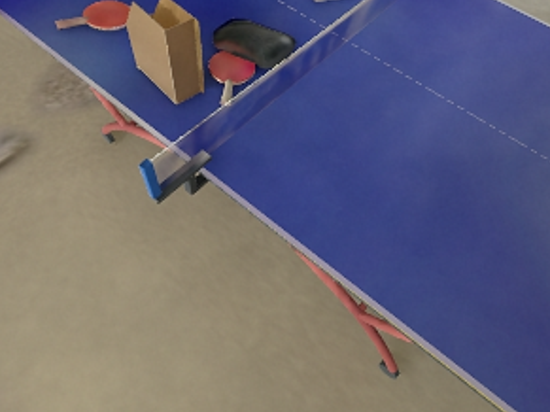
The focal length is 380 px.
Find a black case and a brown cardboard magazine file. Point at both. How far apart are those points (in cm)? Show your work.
Black case: at (244, 34), depth ≈ 131.1 cm
Brown cardboard magazine file: at (165, 46), depth ≈ 98.4 cm
Offset across the image ≈ 24.0 cm
Depth offset = 131.1 - 98.4 = 32.7 cm
Total distance = √(offset across the image² + depth offset²) = √(24.0² + 32.7²) = 40.6 cm
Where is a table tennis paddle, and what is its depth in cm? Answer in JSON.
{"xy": [118, 21], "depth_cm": 129.2}
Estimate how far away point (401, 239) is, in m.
1.002
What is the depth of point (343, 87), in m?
1.271
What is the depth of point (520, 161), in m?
1.191
